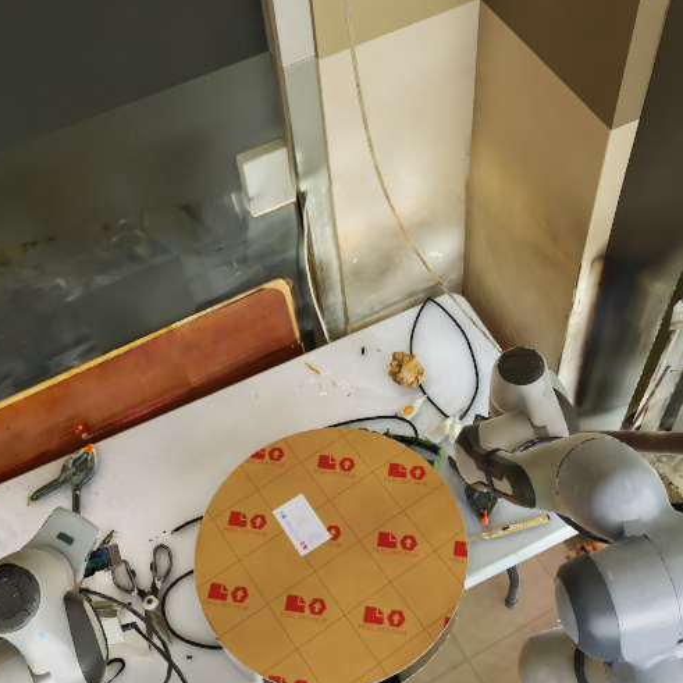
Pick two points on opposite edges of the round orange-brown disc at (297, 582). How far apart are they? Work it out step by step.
Actual size ≈ 48.2 cm
Edge pixels: (210, 626), (457, 502)
Apparent size = √((457 - 210)² + (626 - 502)²) = 276 px
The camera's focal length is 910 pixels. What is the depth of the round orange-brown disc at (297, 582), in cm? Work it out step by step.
Distance = focal length × actual size / apparent size = 910 × 48.2 / 276 = 158.9 cm
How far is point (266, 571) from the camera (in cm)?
159.8
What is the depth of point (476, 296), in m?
2.101
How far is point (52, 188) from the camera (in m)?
1.461
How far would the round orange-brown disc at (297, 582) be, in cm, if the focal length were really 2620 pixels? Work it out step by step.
Distance = focal length × actual size / apparent size = 2620 × 48.2 / 276 = 457.6 cm
